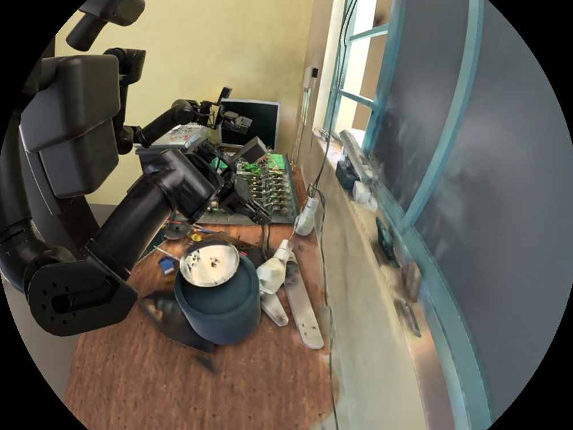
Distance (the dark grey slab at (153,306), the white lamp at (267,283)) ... 29.5 centimetres
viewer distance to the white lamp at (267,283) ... 42.9 centimetres
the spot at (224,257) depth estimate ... 38.6 centimetres
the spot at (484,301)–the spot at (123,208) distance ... 45.9 centimetres
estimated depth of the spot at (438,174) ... 22.3 centimetres
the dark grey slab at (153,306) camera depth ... 38.5 centimetres
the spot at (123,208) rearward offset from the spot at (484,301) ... 8.1 centimetres
